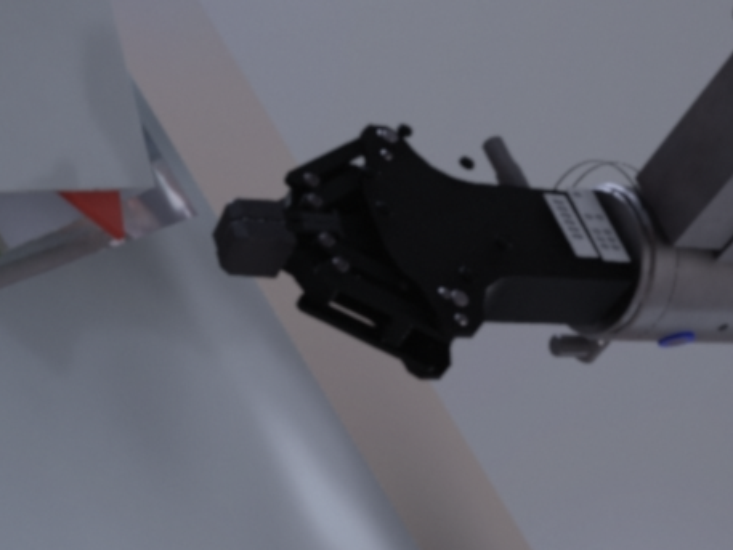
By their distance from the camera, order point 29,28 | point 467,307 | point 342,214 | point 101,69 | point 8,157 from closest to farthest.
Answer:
point 467,307 < point 342,214 < point 8,157 < point 29,28 < point 101,69

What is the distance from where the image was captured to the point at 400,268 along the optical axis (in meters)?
0.382

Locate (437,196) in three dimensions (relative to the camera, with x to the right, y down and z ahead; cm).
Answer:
(2.3, -2.6, 41.4)

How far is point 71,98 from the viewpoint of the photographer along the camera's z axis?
56.9 centimetres

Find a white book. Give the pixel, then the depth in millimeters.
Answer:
[60,119], 554 millimeters

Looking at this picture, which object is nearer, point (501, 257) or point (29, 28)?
point (501, 257)

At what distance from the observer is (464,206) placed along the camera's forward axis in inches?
16.39

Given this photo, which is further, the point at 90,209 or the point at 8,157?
the point at 90,209

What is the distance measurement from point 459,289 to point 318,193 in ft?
0.178

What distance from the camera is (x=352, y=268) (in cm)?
38.0

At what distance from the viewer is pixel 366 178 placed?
40.4 centimetres

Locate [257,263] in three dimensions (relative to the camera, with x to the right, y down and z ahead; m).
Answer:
(-0.033, -0.003, 0.378)

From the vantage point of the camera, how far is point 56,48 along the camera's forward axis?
1.858 ft

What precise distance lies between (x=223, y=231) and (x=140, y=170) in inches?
10.35

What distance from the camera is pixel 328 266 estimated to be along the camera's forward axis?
1.227 ft

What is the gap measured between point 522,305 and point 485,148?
0.236 ft

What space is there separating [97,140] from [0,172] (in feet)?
0.316

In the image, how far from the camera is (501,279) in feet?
1.313
